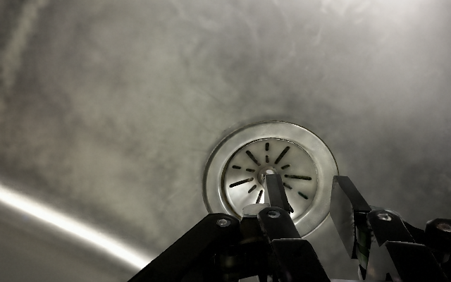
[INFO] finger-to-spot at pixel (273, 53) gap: 127 millimeters.
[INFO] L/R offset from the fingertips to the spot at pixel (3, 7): Left: 198 millimeters.
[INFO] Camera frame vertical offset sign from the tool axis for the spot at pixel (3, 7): Up.
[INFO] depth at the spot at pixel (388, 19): 247 millimeters.
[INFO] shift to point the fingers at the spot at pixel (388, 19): Right: 75 millimeters, up: 86 millimeters.
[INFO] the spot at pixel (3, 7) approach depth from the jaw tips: 92 millimeters.
